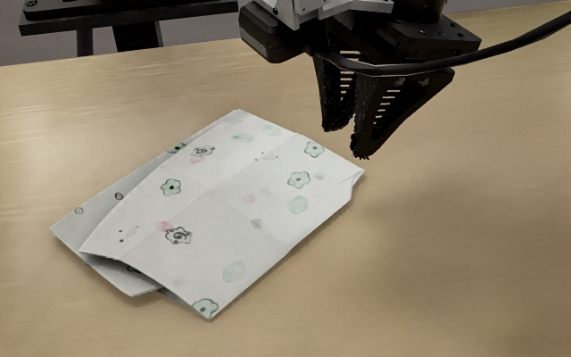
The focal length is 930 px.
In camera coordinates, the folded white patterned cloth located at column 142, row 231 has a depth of 62.7 centimetres.
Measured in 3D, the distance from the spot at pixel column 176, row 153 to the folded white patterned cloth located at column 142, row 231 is 9.9 centimetres.
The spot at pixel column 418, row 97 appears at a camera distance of 59.4 centimetres.
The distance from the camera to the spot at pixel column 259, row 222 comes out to 63.8 centimetres.
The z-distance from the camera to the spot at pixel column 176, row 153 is 70.9 centimetres.
